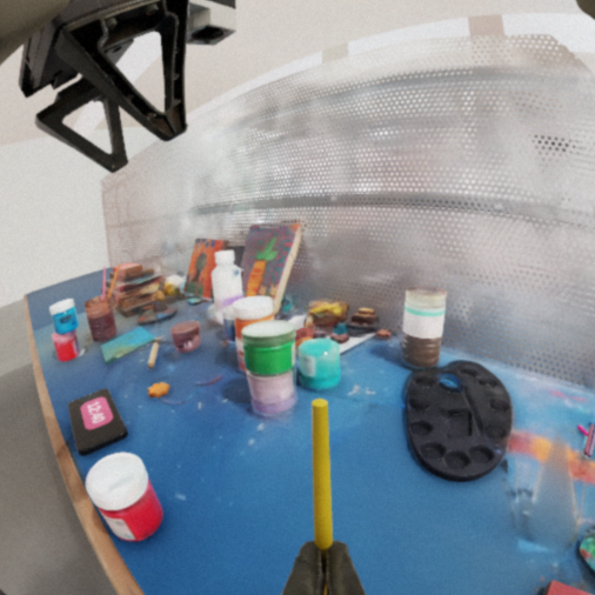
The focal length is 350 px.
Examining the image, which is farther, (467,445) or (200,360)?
(200,360)

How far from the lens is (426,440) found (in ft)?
1.07

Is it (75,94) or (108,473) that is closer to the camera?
(75,94)

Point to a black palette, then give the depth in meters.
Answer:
(454, 438), 0.324 meters

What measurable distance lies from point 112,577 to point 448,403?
0.41m

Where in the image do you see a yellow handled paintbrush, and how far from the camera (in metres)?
(319, 427), 0.065 metres

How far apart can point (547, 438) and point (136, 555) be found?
0.45 metres

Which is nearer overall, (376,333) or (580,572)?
(580,572)

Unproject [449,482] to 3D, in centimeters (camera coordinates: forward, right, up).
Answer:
(27.5, 14.6, -17.4)

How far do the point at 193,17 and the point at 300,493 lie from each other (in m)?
0.39

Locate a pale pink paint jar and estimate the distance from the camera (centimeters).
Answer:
[281,388], 40.8 centimeters

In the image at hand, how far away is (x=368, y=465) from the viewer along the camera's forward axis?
0.31m

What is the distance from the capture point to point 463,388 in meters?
0.42

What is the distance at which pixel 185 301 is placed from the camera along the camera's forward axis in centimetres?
97.9

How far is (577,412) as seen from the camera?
0.34m

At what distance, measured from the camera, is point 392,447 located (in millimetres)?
337

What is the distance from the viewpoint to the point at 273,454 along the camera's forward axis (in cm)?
34.2

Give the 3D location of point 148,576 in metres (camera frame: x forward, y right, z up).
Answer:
(0.194, -0.128, -0.213)

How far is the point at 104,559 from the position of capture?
0.21 meters

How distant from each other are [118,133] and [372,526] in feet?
1.20
